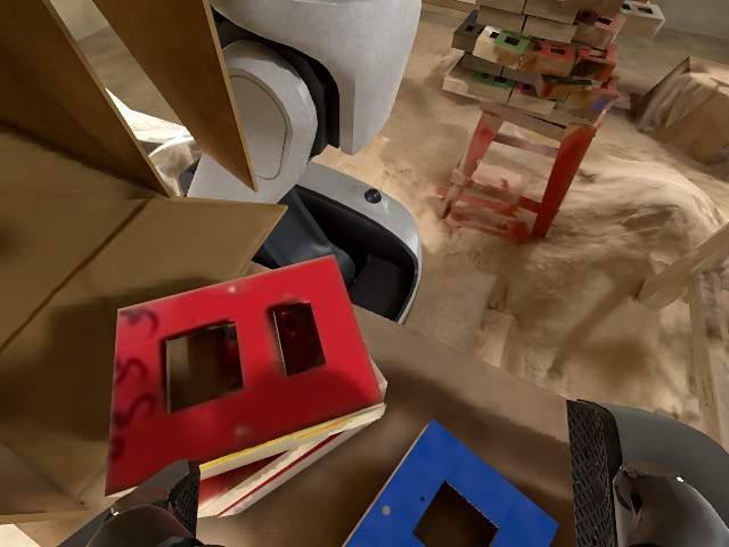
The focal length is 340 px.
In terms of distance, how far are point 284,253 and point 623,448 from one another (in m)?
0.841

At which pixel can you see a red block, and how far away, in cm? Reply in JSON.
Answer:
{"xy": [196, 382], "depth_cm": 18.5}

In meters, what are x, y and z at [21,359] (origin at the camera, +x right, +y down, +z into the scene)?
(-0.265, 0.066, 0.265)

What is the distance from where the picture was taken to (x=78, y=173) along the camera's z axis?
37.8cm

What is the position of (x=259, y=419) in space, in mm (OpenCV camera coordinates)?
(-44, 61, 143)

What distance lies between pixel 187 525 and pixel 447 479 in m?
0.156

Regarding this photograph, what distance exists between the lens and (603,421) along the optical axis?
7.2cm

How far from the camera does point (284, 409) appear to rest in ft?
0.475

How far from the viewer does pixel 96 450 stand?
9.10 inches

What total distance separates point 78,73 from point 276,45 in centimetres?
18.4

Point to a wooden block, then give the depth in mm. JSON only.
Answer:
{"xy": [248, 497], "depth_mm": 194}

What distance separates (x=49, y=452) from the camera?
0.755ft

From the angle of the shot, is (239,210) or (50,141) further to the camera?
(50,141)

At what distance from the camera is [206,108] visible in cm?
28.9

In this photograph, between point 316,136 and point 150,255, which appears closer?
point 150,255

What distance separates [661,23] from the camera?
0.786 m

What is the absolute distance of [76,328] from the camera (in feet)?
0.913

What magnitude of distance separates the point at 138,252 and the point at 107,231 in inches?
1.84

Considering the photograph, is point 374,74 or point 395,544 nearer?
point 395,544
